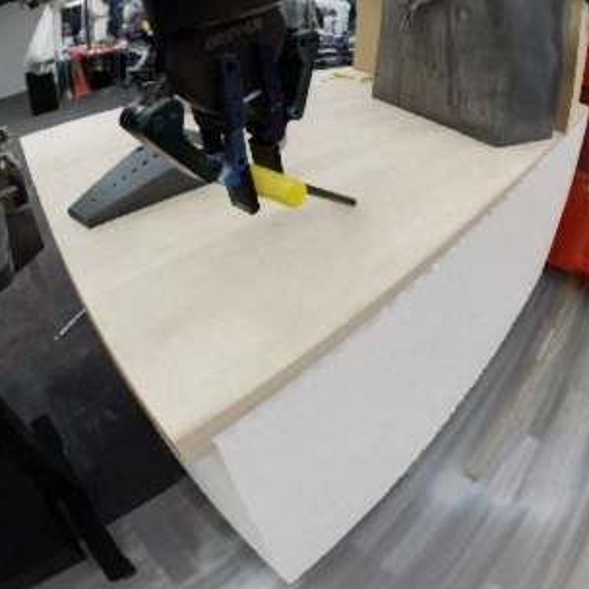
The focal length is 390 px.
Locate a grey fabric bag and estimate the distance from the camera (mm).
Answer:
[471,55], 485 mm

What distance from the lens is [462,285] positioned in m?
0.441

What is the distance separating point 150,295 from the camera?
0.958 feet

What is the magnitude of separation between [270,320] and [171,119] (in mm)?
156

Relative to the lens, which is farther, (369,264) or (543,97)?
(543,97)

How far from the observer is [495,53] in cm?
45.5

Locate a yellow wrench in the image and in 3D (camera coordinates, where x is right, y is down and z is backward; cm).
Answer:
(274, 185), at (-1.3, -6.4, -22.1)

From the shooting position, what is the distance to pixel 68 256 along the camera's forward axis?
329mm

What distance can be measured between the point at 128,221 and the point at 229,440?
0.257 metres

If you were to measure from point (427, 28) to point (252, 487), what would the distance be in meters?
0.684

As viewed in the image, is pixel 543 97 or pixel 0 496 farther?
pixel 0 496

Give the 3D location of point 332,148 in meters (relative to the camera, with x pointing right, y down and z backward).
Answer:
(0.054, -0.213, -0.531)

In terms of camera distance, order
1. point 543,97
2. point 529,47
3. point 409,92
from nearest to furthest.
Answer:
1. point 529,47
2. point 543,97
3. point 409,92

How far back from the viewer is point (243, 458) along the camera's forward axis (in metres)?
0.254

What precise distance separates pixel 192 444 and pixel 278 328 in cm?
9.8

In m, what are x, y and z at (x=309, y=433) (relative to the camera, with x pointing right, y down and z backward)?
(0.010, 0.117, -0.311)

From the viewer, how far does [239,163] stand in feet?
0.673

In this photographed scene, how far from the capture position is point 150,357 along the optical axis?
24.6cm

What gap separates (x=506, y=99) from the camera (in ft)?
1.615
